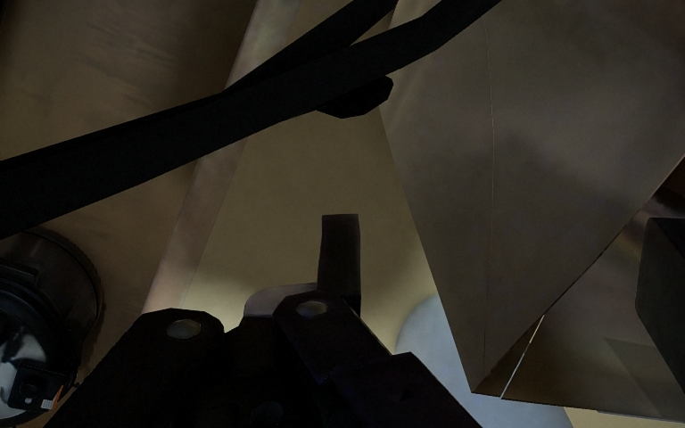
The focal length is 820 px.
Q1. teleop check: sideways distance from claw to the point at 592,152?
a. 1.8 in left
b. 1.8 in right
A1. b

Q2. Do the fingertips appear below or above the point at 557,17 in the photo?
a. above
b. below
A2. b

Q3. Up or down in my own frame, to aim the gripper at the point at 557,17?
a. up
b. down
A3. a

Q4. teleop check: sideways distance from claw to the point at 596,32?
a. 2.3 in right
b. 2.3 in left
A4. a

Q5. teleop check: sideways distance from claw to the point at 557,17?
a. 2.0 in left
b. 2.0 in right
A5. b

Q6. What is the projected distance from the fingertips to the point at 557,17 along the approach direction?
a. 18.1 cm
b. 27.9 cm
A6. a

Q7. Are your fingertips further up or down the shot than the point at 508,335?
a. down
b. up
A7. b

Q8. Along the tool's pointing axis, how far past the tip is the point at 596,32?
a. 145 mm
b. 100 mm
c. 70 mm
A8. a

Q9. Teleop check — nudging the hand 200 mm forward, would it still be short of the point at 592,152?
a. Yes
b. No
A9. b

